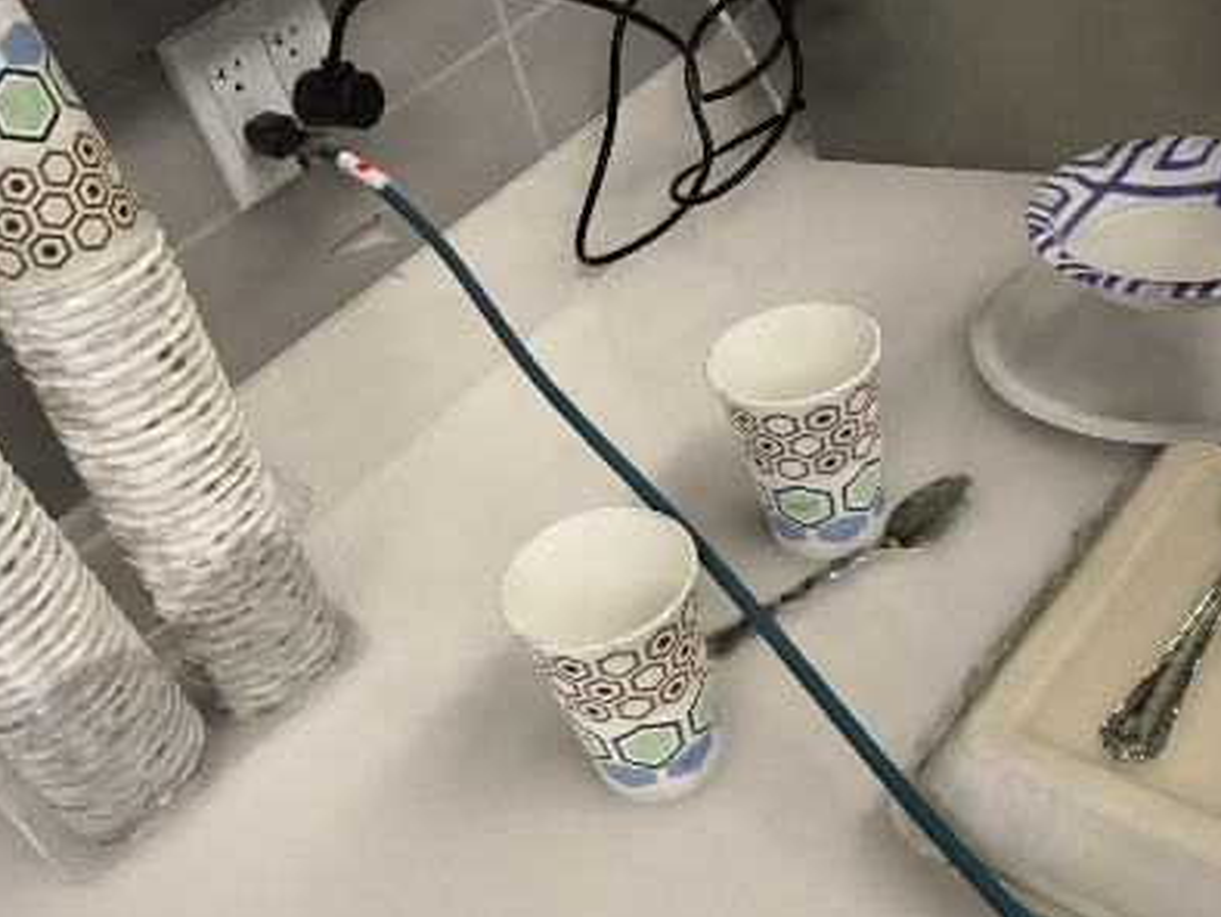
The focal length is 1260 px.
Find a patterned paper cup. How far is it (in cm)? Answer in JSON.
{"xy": [596, 630], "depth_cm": 60.4}
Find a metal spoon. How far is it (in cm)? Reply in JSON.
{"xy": [925, 509], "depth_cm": 67.1}
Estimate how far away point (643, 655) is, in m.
0.517
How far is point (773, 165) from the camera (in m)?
1.080
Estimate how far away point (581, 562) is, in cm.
58.8
